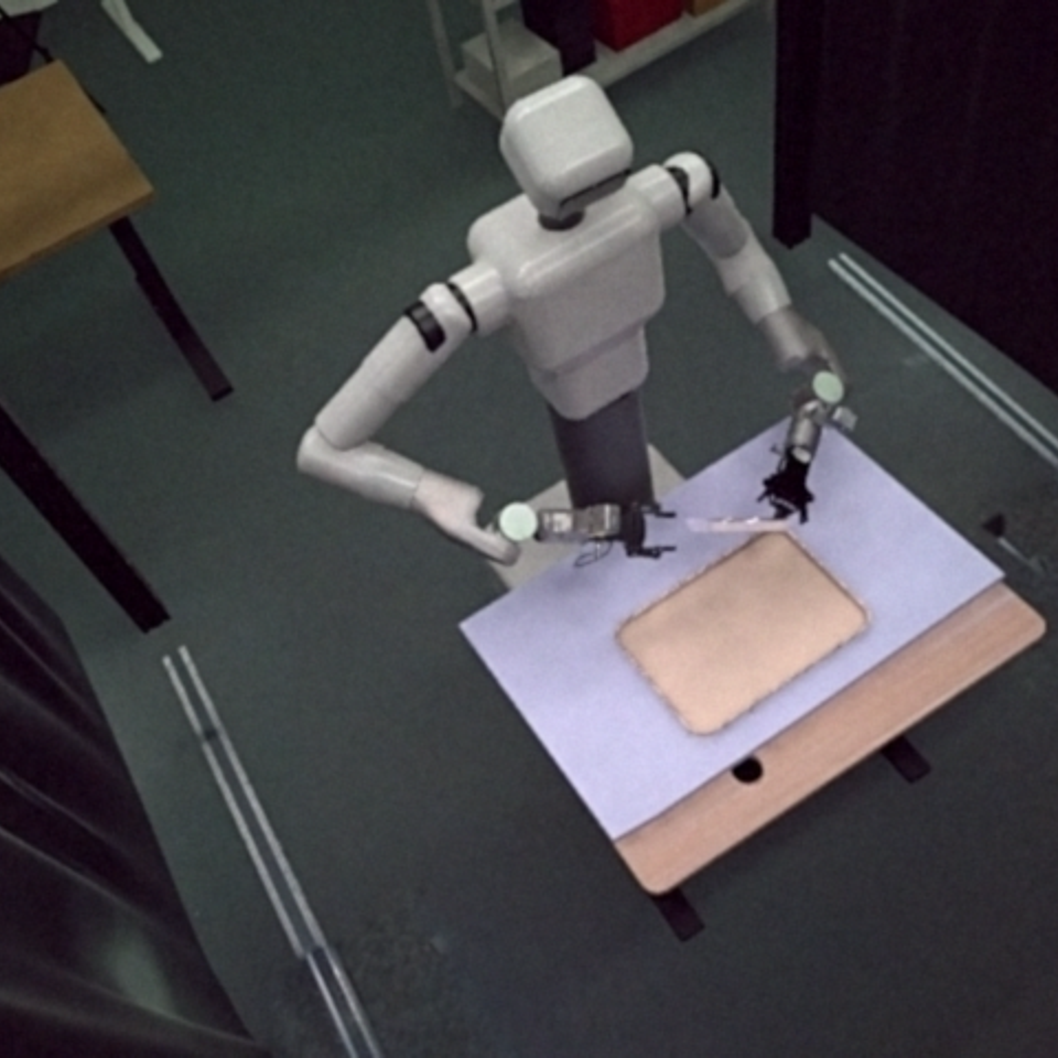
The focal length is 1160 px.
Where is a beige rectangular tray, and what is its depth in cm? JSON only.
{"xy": [794, 616], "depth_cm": 199.2}
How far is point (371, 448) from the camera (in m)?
1.84
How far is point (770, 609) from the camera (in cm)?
200.8
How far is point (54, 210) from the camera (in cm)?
279.9
